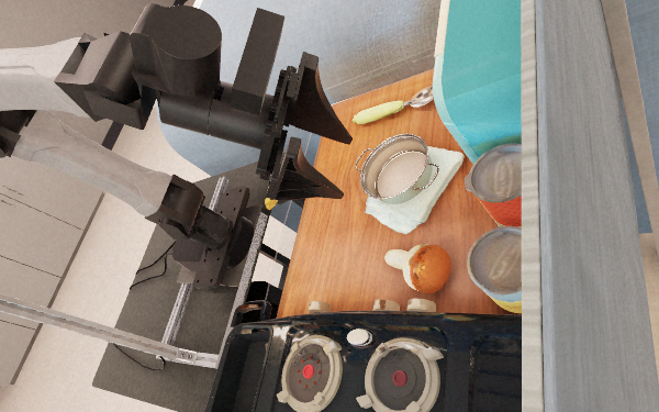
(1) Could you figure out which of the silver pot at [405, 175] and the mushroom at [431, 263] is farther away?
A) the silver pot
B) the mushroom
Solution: A) the silver pot
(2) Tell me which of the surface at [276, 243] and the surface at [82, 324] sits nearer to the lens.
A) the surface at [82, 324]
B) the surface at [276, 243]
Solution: A) the surface at [82, 324]
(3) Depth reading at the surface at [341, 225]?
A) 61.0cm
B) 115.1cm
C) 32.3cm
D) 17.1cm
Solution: A) 61.0cm
